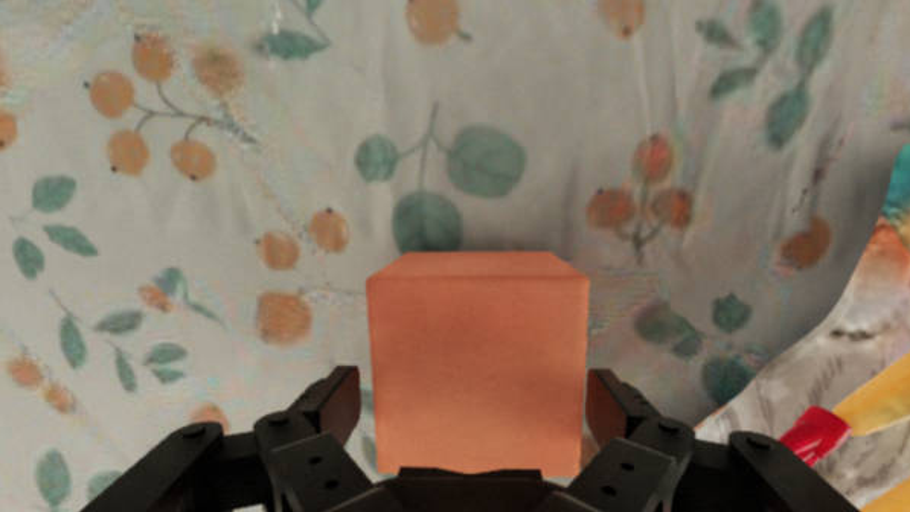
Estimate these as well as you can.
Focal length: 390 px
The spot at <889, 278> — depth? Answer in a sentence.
Looking through the camera, the spot at <889, 278> is about 155 mm away.
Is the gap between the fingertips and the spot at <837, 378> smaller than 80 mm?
no
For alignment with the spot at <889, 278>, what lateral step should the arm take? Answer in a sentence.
The lateral move that lines the hand up with the spot at <889, 278> is 165 mm to the right.
